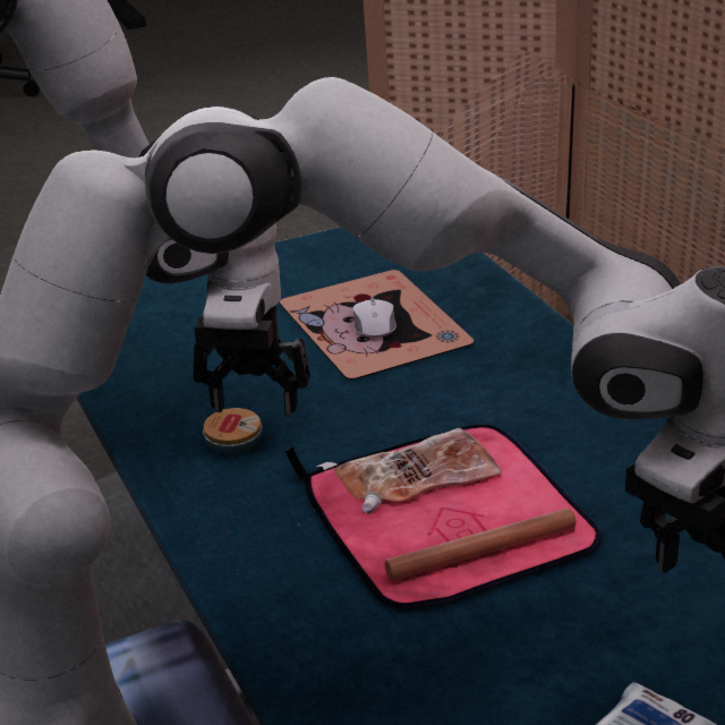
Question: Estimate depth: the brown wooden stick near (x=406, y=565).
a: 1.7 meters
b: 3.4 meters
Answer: a

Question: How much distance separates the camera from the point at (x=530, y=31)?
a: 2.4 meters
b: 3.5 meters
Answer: a

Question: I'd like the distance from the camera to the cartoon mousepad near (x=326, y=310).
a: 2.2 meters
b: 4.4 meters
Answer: a

